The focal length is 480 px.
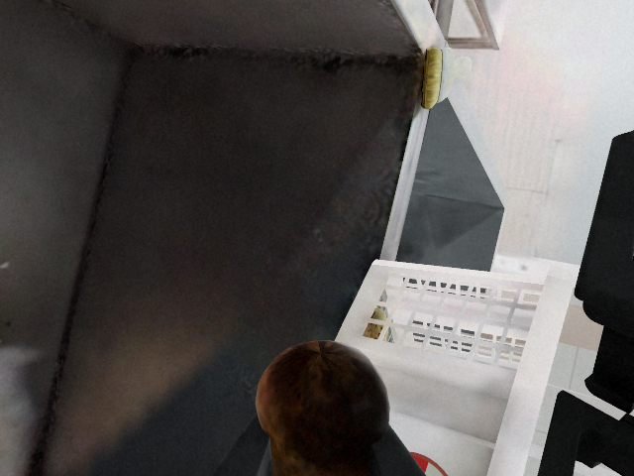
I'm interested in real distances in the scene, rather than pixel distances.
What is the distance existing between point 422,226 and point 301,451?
1.442 m

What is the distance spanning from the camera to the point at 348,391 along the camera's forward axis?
82 millimetres

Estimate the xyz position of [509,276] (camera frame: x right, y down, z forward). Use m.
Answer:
(0.157, 0.031, 0.395)

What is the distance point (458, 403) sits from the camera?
0.356 metres

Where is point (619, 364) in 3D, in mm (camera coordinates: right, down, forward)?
(126, 52, 201)

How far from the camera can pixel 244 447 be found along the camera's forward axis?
82mm

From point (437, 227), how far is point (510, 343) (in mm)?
991

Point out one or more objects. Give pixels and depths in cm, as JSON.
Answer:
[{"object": "white plastic basket", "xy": [492, 426], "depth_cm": 33.8}, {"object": "dark brown food", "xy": [337, 417], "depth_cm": 8.1}, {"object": "brush", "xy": [437, 78], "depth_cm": 45.3}]

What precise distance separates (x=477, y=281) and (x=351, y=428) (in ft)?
1.129

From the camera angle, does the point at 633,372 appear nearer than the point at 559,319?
Yes

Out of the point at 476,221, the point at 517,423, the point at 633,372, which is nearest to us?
the point at 633,372

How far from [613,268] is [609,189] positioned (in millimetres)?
36

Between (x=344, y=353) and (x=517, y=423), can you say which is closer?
(x=344, y=353)

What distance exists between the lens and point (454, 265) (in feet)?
4.713

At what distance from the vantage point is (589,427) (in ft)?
0.586

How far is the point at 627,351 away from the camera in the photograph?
0.645 ft

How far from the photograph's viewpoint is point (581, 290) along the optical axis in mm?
105

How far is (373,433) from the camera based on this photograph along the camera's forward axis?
0.083 meters
